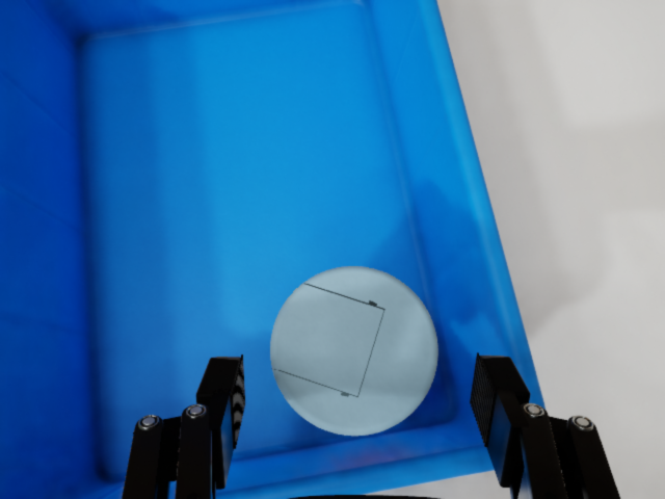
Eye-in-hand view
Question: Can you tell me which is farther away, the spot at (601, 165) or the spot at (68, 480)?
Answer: the spot at (601, 165)

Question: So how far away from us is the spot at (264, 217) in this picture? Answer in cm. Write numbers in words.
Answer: twenty-six centimetres

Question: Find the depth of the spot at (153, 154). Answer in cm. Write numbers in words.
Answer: twenty-seven centimetres

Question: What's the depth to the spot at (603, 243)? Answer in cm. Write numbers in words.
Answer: twenty-six centimetres

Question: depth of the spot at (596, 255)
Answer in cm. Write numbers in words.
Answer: twenty-six centimetres

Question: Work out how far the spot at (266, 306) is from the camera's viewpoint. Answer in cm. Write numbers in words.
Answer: twenty-five centimetres

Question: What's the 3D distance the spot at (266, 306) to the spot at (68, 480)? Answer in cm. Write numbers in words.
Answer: ten centimetres

